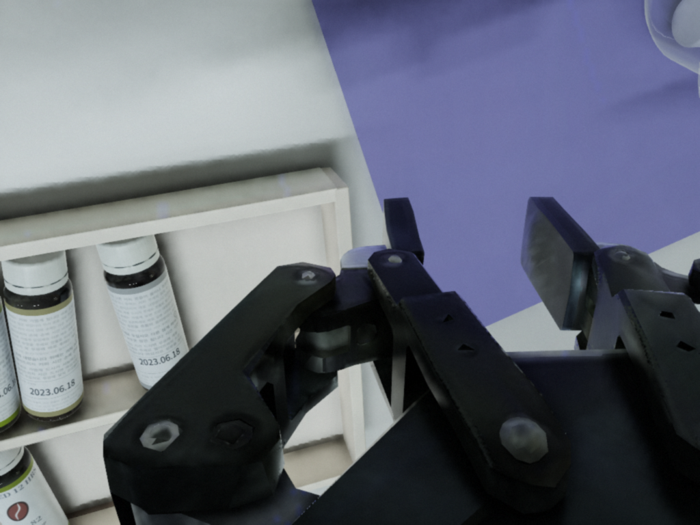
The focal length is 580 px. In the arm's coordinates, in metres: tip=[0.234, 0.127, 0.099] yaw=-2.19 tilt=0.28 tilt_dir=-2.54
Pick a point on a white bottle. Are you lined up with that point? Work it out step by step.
White bottle: pixel (42, 368)
Going straight down, the gripper lands at: (368, 126)
Gap right in the picture ≈ -0.143 m
Gap up in the picture ≈ -0.074 m
Picture right, in the arm's axes = (cos(yaw), sin(yaw)) = (cos(-2.19), sin(-2.19)) = (-0.580, -0.814)
Picture up, in the arm's axes = (-sin(yaw), cos(yaw)) = (0.814, -0.580)
Move = gap right · picture right + gap up · picture up = -0.143 · (-0.580, -0.814) + (-0.074) · (0.814, -0.580) = (0.023, 0.159) m
Goal = tip + move = (0.234, 0.127) + (0.023, 0.159) = (0.257, 0.286) m
Distance to move = √(0.023² + 0.159²) = 0.161 m
Lined up (within 0.02 m)? 0.161 ≥ 0.02, so no
